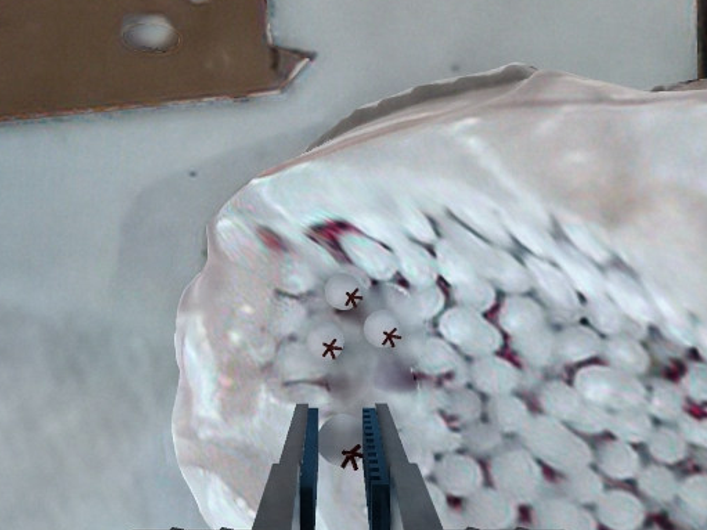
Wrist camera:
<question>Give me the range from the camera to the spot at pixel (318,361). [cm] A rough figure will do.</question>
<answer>The spot at pixel (318,361) sits about 24 centimetres away.</answer>
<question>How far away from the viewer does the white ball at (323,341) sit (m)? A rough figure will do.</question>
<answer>Maybe 0.24 metres.</answer>
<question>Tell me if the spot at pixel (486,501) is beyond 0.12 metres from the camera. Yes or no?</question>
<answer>yes</answer>
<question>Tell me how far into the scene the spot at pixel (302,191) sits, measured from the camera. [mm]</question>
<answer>203 millimetres from the camera.</answer>
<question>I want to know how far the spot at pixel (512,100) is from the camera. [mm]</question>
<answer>Approximately 193 millimetres.</answer>
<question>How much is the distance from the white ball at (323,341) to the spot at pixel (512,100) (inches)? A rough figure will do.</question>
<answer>The distance is about 4 inches.</answer>
